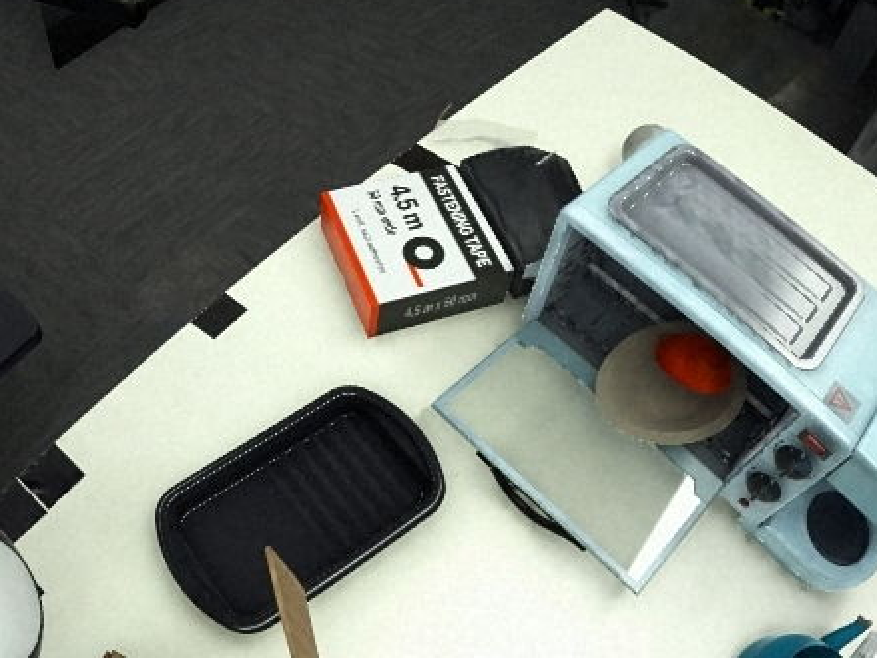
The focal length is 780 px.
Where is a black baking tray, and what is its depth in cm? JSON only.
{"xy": [288, 497], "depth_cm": 70.3}
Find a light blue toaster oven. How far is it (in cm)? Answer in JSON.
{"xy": [824, 483], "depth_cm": 71.8}
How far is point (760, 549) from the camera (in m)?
0.73
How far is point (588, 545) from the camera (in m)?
0.66
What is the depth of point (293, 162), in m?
1.96
